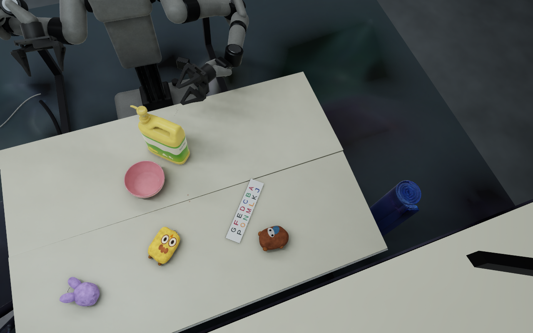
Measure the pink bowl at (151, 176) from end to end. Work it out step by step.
Real span ≈ 13.2 cm
Endpoints: (124, 179), (164, 179)
Span in pixels = 164 - 124 = 40 px
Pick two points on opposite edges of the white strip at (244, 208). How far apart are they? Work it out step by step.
Real span ≈ 23.0 cm
Endpoints: (232, 240), (256, 180)
Span in pixels = √((256 - 232)² + (240 - 180)²) = 65 px
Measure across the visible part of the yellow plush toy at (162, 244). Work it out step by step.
Real span ≈ 7.7 cm
Endpoints: (153, 238), (174, 251)
Span in pixels = √((174 - 153)² + (251 - 238)²) = 25 px
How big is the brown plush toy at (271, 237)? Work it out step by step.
Real span ≈ 9.8 cm
Endpoints: (259, 240), (288, 235)
Span in pixels = √((288 - 259)² + (240 - 235)²) = 29 px
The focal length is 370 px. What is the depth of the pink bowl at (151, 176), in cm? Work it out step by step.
Depth = focal length × real span / span in pixels = 370 × 13.2 / 40 = 122.1 cm
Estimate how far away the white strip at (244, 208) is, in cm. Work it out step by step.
Depth = focal length × real span / span in pixels = 370 × 23.0 / 65 = 130.9 cm
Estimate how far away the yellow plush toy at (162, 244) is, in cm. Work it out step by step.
Depth = focal length × real span / span in pixels = 370 × 7.7 / 25 = 114.0 cm
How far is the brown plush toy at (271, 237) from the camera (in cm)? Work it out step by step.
Depth = focal length × real span / span in pixels = 370 × 9.8 / 29 = 125.0 cm
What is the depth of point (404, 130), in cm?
237.3
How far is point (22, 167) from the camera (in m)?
1.296
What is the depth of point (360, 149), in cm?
229.0
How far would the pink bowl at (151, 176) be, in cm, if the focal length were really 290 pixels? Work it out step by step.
Depth = focal length × real span / span in pixels = 290 × 13.2 / 40 = 95.7 cm
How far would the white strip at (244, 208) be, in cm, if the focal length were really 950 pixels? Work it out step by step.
Depth = focal length × real span / span in pixels = 950 × 23.0 / 65 = 336.2 cm
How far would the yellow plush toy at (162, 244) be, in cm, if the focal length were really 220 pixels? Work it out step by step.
Depth = focal length × real span / span in pixels = 220 × 7.7 / 25 = 67.8 cm
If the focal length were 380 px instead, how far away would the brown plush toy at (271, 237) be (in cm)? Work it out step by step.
Depth = focal length × real span / span in pixels = 380 × 9.8 / 29 = 128.4 cm
